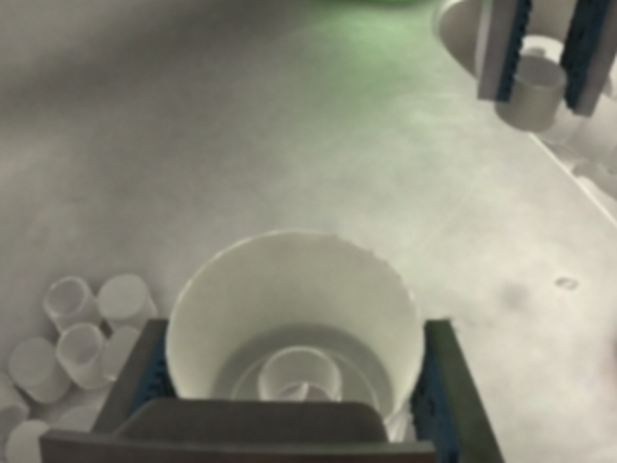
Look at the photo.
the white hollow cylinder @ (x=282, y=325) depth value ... 17.0 centimetres.
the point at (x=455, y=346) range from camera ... 11.8 centimetres.
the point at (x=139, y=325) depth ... 20.8 centimetres.
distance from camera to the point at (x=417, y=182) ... 26.0 centimetres.
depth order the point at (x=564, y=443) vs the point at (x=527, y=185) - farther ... The point at (x=527, y=185).
